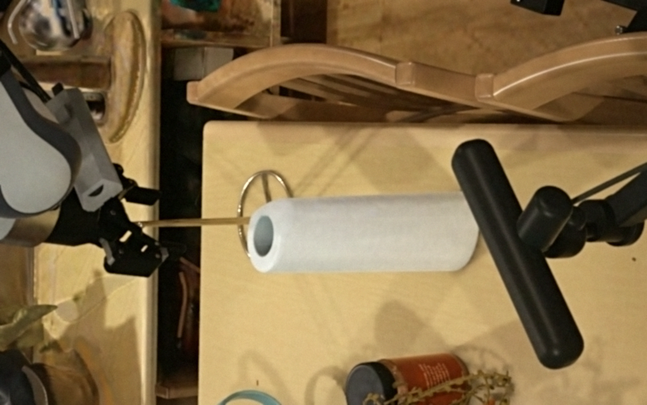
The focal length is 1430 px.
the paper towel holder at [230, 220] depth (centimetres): 191
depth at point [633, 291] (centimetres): 147
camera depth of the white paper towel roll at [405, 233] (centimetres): 157
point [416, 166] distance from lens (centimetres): 173
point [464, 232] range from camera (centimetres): 163
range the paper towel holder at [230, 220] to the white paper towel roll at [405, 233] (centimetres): 40
